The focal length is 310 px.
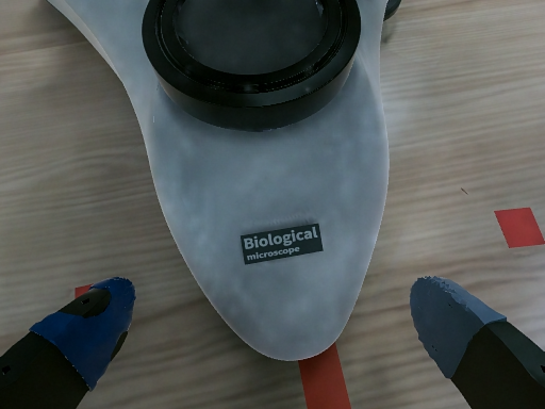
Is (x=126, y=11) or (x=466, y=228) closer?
(x=126, y=11)

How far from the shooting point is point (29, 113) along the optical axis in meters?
0.19

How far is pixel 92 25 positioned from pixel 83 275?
0.12 meters

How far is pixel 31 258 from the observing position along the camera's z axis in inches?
6.18

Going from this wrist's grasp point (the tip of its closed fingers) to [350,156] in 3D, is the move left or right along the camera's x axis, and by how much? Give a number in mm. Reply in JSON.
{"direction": "right", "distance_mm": 24}

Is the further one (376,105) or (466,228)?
(466,228)

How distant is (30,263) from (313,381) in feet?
0.49

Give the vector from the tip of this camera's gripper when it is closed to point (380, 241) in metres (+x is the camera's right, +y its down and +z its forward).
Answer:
(0.054, -0.005, 0.042)

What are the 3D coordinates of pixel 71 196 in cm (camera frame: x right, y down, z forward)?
(-10.9, -0.4, 16.9)

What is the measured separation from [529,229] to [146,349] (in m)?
0.20

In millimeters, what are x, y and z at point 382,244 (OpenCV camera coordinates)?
(56, 20, 157)

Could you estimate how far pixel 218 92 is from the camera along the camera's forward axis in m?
0.08

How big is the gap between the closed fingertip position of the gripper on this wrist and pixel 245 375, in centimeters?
5.8

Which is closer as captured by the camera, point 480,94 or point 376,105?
point 376,105

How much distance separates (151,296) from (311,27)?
0.436 feet

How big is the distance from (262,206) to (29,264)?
0.14 meters

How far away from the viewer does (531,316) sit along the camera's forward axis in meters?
0.14

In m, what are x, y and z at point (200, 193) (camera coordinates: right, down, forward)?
(-0.022, -0.003, 0.096)

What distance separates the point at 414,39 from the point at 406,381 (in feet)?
0.66

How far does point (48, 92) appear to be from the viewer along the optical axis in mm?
194

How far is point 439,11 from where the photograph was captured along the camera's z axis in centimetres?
21.3

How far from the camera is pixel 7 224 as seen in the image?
164mm

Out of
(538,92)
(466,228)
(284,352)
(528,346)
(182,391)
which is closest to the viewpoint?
(528,346)

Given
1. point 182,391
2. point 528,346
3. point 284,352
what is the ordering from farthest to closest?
point 182,391, point 284,352, point 528,346

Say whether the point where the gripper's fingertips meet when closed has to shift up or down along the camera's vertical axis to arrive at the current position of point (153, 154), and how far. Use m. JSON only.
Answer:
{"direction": "up", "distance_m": 0.040}

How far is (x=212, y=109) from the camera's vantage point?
8.3 centimetres

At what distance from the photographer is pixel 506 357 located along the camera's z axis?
0.259ft
